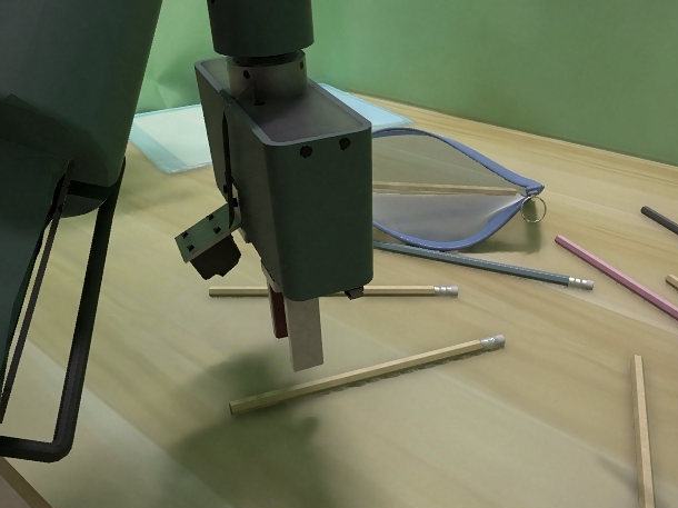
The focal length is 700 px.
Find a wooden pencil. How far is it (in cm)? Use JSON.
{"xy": [386, 371], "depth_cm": 44.2}
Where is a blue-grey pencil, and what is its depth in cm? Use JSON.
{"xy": [391, 246], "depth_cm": 59.2}
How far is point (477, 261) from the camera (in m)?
0.566
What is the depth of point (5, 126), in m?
0.167
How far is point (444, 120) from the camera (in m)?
0.926
